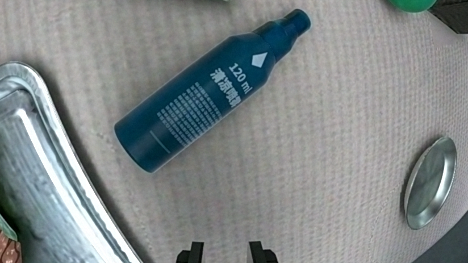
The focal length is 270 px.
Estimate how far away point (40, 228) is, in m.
0.18
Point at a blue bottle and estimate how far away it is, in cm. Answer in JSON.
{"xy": [151, 120], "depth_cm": 15.4}
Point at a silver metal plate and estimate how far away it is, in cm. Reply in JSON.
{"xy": [430, 190], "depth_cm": 30.3}
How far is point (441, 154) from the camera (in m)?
0.30
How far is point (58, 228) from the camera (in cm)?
18.1
